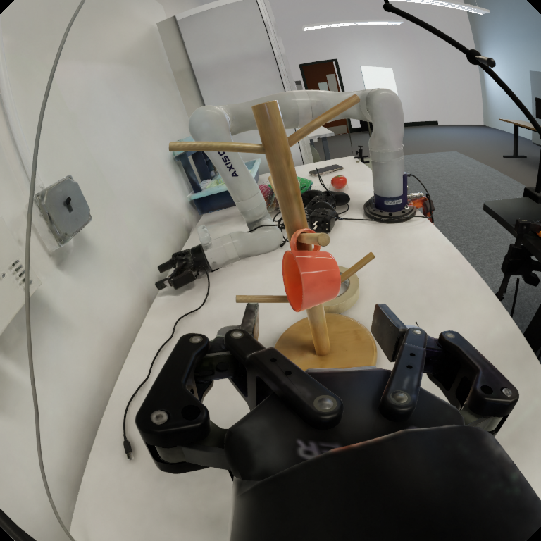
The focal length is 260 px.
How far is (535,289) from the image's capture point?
3.243ft

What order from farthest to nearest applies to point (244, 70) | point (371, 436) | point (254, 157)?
point (254, 157) → point (244, 70) → point (371, 436)

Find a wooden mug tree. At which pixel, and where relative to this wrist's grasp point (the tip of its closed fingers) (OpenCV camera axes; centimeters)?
(275, 141), offset (-2.6, -13.3, 2.5)

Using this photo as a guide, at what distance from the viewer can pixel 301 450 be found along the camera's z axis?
58 millimetres

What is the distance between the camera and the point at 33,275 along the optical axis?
0.251 m

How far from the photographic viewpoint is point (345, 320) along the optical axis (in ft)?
1.332

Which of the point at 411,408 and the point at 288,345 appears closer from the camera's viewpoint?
the point at 411,408

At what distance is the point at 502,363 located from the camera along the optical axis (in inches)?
10.00

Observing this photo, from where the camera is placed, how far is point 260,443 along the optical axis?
6.1 cm

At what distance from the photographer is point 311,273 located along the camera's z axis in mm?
215

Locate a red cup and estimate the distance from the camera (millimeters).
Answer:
(304, 287), 212 millimeters

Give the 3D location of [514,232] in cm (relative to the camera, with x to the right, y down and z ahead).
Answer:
(55.3, -8.5, 39.0)

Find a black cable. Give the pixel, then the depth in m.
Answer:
(129, 453), 0.290 m

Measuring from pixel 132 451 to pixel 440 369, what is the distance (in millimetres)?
433

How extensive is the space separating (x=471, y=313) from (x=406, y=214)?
35.5cm

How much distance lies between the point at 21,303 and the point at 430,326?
0.608 m

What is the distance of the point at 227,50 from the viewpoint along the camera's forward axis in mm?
950

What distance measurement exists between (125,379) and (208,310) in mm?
237

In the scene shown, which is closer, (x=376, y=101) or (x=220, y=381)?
(x=220, y=381)

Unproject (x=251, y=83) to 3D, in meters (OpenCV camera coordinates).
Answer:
(-0.100, -0.963, 1.077)
